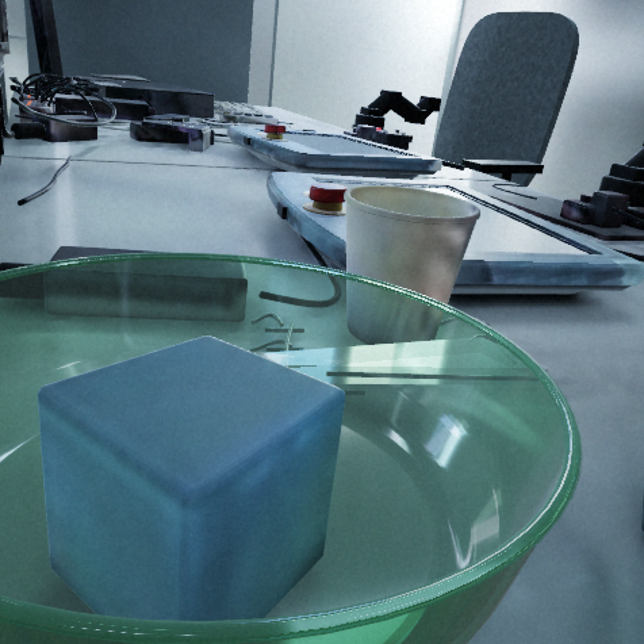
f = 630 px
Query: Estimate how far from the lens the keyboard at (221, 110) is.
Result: The depth is 149.1 cm.
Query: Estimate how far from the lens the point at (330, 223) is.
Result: The depth is 45.9 cm.
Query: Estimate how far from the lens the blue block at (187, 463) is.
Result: The depth is 13.4 cm.
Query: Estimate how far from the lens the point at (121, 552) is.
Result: The depth is 14.7 cm.
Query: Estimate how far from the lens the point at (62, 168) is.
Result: The depth is 71.6 cm.
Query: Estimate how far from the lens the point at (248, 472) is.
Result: The depth is 13.9 cm.
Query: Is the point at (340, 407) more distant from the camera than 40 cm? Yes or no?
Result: No.
